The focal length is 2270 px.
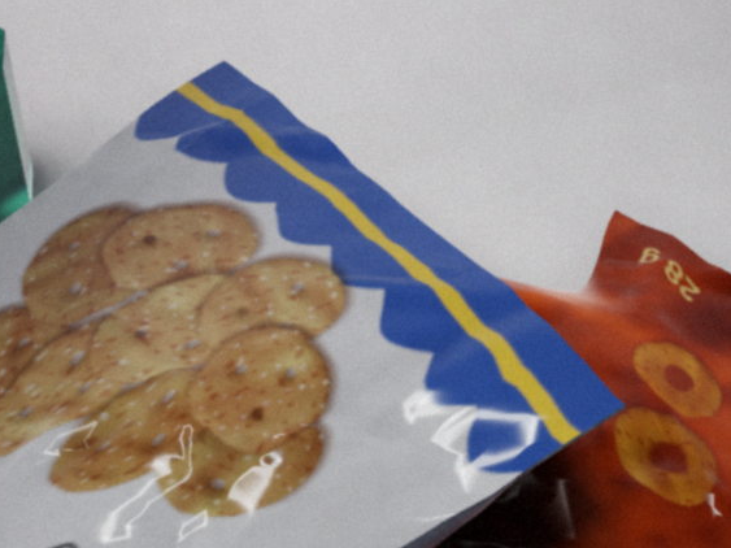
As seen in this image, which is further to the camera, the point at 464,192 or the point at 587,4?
the point at 587,4

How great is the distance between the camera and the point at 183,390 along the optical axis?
351 mm

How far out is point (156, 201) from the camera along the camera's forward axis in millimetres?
409

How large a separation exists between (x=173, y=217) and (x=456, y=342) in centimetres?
6.5

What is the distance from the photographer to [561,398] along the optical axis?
35.3 cm

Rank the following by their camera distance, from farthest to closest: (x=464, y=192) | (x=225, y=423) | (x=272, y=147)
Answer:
(x=464, y=192) > (x=272, y=147) > (x=225, y=423)

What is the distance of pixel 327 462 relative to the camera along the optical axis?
1.141ft

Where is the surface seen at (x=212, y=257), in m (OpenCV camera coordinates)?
(-0.026, -0.003, 0.385)

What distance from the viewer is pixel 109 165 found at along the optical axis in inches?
17.03

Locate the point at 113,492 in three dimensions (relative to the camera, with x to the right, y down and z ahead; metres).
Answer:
(-0.038, 0.033, 0.345)

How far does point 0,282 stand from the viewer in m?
0.409

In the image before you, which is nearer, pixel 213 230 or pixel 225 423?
pixel 225 423

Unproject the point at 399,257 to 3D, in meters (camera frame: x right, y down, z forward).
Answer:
(0.006, -0.003, 0.381)

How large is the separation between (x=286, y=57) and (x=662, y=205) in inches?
4.18

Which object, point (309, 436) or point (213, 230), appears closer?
point (309, 436)

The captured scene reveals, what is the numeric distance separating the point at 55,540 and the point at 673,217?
0.197 meters

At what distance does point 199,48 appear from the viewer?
21.85 inches

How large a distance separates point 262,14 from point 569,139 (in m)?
0.092

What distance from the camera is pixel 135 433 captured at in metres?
0.351

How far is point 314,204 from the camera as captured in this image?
398 mm

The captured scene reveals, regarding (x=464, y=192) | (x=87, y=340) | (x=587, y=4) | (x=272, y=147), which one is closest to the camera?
(x=87, y=340)

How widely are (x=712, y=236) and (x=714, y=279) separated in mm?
46

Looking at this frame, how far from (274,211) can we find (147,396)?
0.056 m
